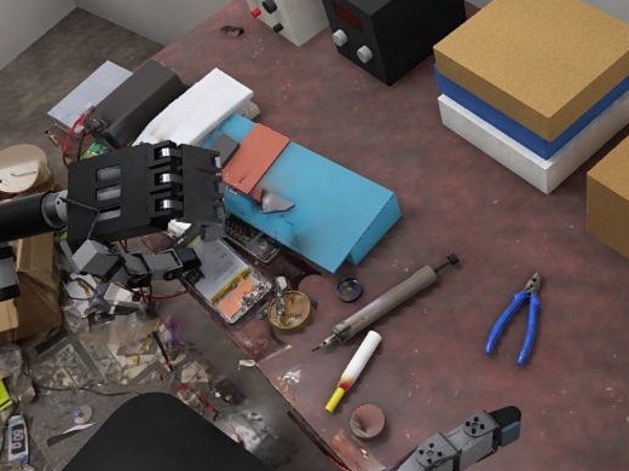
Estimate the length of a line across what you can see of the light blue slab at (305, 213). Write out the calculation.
Real size ≈ 12.6 cm
Endpoints: (286, 246), (335, 163)
Size in pixels = √((335 - 286)² + (246 - 163)²) = 96 px
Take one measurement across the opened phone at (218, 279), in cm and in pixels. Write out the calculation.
Real size ≈ 7.3 cm
Endpoints: (201, 298), (241, 256)
Size in pixels = √((241 - 201)² + (298 - 256)²) = 58 px
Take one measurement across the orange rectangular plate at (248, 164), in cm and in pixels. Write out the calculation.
Real size ≈ 9.6 cm
Endpoints: (231, 186), (274, 131)
Size in pixels = √((274 - 231)² + (186 - 131)²) = 70 px
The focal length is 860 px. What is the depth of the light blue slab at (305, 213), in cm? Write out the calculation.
Depth = focal length · real size / size in pixels = 860 · 12.6 / 96 = 112.9 cm
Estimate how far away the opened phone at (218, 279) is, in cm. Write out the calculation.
Depth = focal length · real size / size in pixels = 860 · 7.3 / 58 = 108.2 cm
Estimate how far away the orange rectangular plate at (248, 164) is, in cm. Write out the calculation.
Depth = focal length · real size / size in pixels = 860 · 9.6 / 70 = 117.9 cm
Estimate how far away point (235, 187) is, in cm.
113.1
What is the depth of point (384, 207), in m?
1.04
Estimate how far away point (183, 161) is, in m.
0.99
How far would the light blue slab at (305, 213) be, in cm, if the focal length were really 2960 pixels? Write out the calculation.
Depth = focal length · real size / size in pixels = 2960 · 12.6 / 96 = 388.5 cm
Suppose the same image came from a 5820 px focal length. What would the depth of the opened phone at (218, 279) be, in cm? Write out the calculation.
Depth = focal length · real size / size in pixels = 5820 · 7.3 / 58 = 732.5 cm
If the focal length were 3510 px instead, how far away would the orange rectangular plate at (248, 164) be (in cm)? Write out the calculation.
Depth = focal length · real size / size in pixels = 3510 · 9.6 / 70 = 481.4 cm
